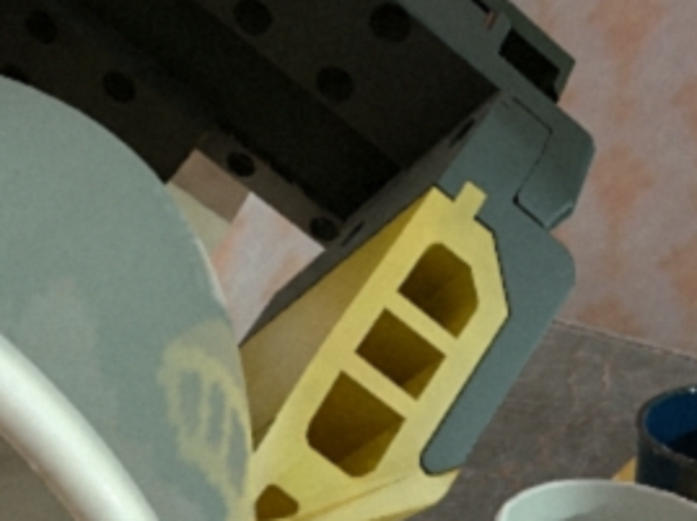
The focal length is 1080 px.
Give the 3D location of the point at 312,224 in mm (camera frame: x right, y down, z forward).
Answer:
(-7, -7, 210)

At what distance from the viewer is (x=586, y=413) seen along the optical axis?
69.3 centimetres

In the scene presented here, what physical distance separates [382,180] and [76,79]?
0.184 feet

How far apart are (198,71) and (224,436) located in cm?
11.4

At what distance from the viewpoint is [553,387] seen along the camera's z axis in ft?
2.401

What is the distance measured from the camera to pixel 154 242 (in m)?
0.090

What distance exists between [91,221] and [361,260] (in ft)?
0.263

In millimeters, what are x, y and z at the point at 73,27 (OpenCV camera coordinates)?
(-46, -39, 181)

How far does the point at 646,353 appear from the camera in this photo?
2.556 ft

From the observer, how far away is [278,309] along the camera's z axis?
0.598 ft

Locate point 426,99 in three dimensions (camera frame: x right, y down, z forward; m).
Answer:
(0.012, -0.024, 0.167)

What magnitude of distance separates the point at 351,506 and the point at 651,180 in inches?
30.21

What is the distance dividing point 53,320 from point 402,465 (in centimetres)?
8.6

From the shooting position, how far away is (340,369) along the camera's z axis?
5.49 inches

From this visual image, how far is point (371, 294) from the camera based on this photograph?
0.469 feet

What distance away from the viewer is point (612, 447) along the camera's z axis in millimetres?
650

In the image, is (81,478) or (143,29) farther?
(143,29)

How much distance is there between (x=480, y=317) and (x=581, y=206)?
786 millimetres

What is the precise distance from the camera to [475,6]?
0.555ft
